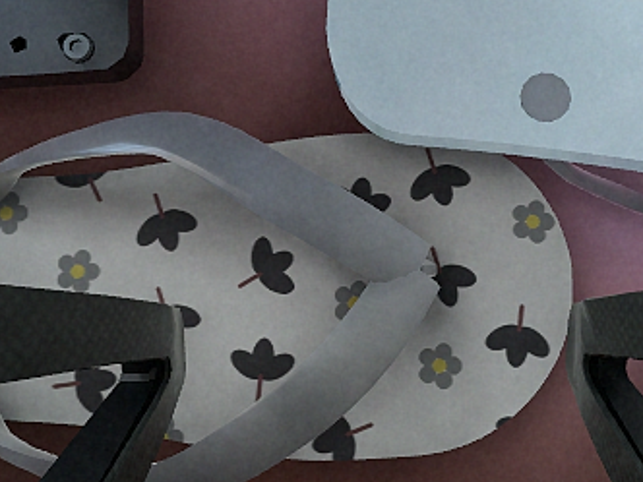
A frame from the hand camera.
Point (628, 455) and point (450, 246): which is further from the camera?
Point (450, 246).

Estimate how far from the lens point (221, 403) is. A rough figure will do. Write numbers in words.
Fifteen centimetres.

depth of point (215, 422)
A rough figure will do. Write numbers in words.
Fifteen centimetres.

